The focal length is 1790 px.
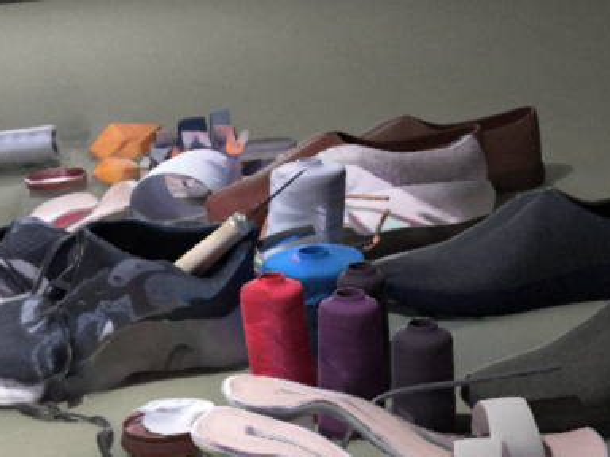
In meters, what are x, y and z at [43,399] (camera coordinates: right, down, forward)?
(-0.185, 0.121, 1.272)

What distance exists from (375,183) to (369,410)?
1.316ft

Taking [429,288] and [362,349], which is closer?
[362,349]

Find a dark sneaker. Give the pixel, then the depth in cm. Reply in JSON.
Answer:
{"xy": [102, 340], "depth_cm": 126.5}

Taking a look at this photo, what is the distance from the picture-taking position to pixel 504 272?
4.423 feet

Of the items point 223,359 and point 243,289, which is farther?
point 223,359

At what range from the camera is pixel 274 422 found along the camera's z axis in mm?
1038

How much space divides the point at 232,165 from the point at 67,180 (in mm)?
218

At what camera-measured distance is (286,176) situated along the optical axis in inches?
53.12

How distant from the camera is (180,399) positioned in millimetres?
1213

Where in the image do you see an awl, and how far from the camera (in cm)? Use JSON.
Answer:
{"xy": [202, 251], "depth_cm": 128.4}

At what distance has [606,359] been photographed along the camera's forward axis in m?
1.144

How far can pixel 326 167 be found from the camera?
1364 mm

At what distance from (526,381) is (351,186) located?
0.368 metres

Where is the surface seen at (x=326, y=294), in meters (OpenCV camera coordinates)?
(0.015, 0.046, 1.239)

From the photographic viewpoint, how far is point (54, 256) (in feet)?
4.522

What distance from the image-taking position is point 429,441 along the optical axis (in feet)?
3.658

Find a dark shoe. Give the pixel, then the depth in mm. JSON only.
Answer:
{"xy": [509, 259], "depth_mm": 1351}

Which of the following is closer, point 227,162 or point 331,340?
point 331,340

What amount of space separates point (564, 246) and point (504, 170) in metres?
0.355
